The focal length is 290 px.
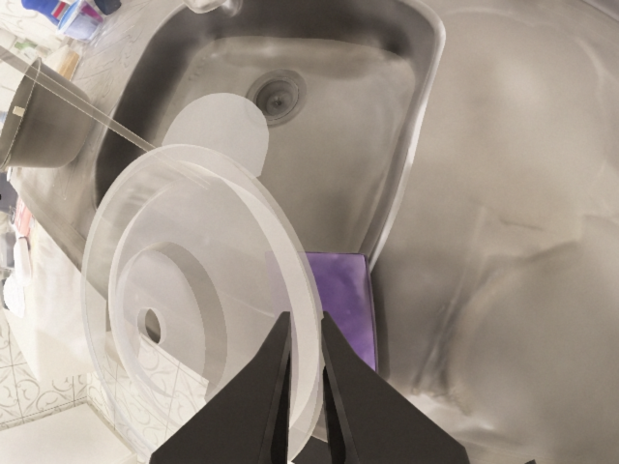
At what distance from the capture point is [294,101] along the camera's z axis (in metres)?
0.366

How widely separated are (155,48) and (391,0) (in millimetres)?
356

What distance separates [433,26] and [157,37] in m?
0.400

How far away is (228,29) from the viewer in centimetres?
37.4

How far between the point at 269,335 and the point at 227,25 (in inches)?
18.75

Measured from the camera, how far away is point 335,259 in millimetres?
198

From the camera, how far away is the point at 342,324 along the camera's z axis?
0.193 meters

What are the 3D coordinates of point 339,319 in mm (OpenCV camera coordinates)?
(21, 61, 194)

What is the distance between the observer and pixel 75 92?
309 mm

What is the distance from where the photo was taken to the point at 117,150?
1.206ft

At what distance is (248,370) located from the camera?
65mm

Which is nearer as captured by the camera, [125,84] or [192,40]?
[125,84]

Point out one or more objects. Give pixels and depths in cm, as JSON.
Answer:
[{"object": "drain strainer", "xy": [281, 94], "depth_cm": 39.2}]

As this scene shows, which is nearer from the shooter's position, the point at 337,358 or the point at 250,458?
the point at 250,458

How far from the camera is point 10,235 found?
76.7 cm

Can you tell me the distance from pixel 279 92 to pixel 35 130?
1.214 feet

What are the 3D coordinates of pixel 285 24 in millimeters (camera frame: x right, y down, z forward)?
(-33, -291, 330)

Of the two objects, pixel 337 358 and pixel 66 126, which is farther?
pixel 66 126
